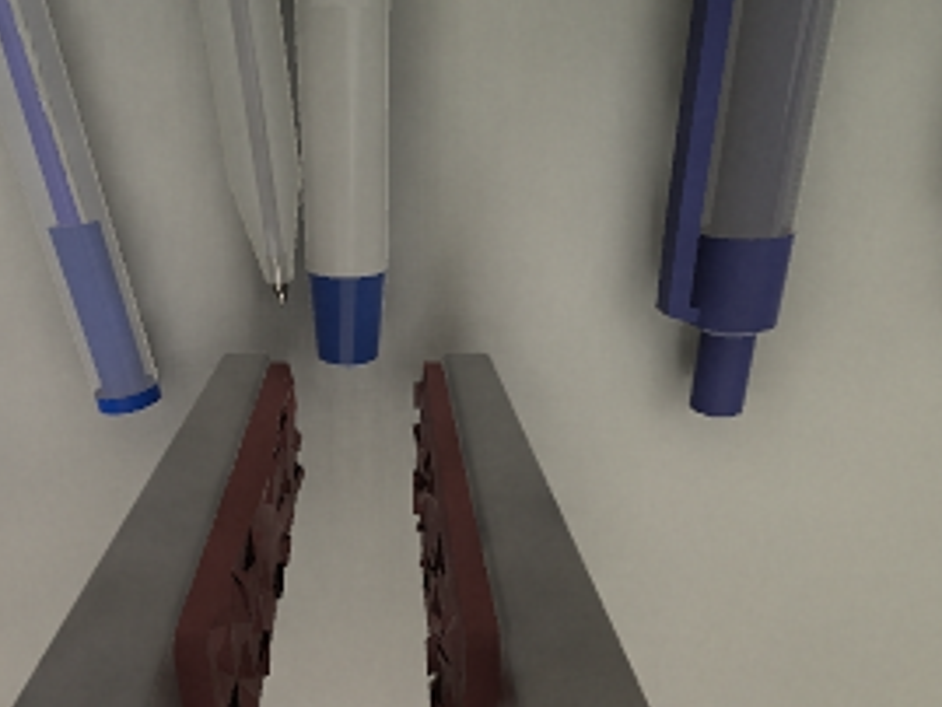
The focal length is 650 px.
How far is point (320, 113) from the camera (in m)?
0.061
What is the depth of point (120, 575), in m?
0.041
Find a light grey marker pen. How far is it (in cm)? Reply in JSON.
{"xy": [358, 64], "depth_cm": 6.0}
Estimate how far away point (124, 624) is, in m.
0.037
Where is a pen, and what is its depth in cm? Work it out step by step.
Location: (747, 159)
Opposite edges: (679, 116), (812, 141)
Apparent size = √((812 - 679)² + (141 - 116)²) = 135 px
True size ≈ 1.2 cm
Depth = focal length · true size / apparent size = 650 · 1.2 / 135 = 5.8 cm
